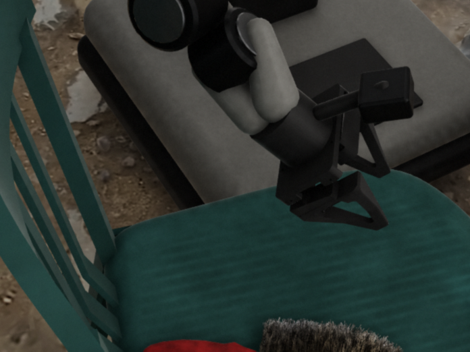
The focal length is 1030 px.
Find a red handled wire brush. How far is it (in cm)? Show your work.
Location: (274, 343)
Edge pixels: (262, 334), (377, 334)
Apparent span = 377 - 262 = 115 px
Real span ≈ 10.9 cm
Depth = focal length · real span / apparent span = 1030 · 10.9 / 115 = 97.6 cm
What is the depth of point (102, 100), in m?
1.692
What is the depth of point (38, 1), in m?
1.832
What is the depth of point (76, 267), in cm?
148.0
